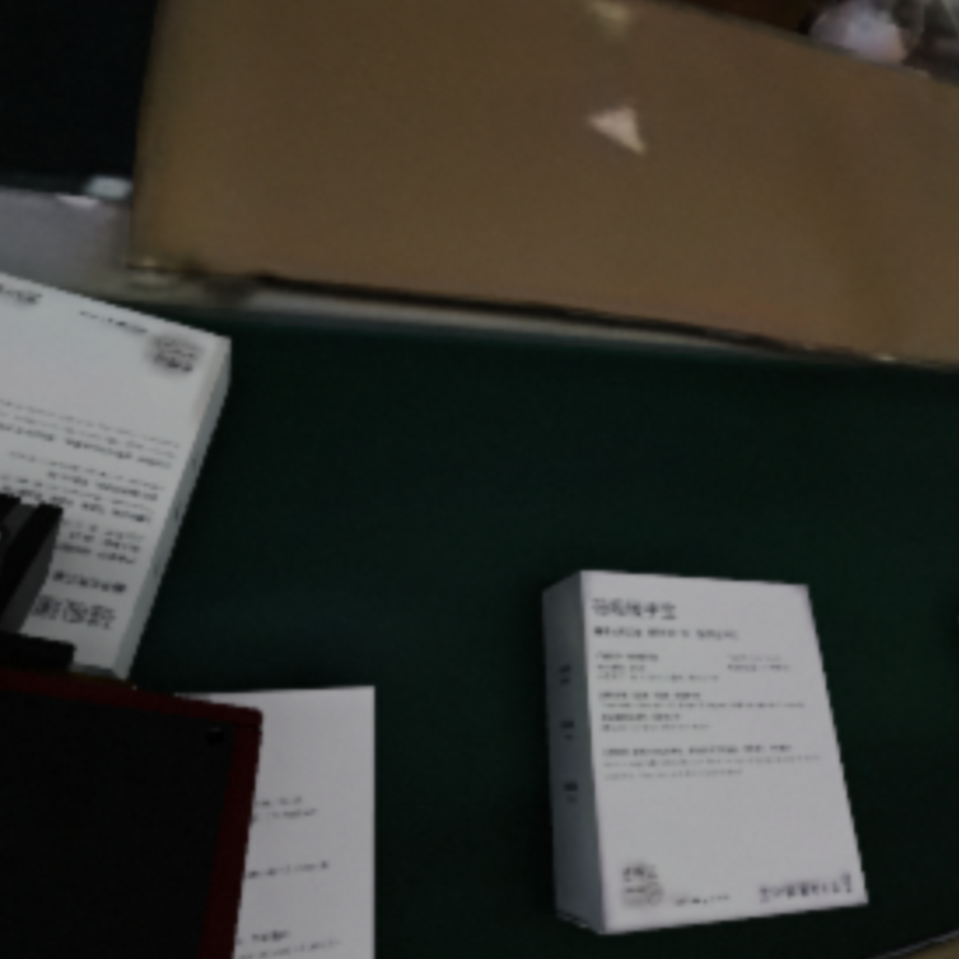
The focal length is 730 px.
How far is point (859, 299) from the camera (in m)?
0.505
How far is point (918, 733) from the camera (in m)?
0.395
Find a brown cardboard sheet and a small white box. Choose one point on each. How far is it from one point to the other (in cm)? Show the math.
Brown cardboard sheet: pixel (572, 124), depth ≈ 47.7 cm
Small white box: pixel (642, 775), depth ≈ 28.6 cm
Difference across the image ≈ 33.5 cm
Depth difference = 47.7 − 28.6 = 19.1 cm
Straight-line distance = √(difference across the image² + depth difference²) = √(33.5² + 19.1²) = 38.6 cm
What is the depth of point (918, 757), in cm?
38.8
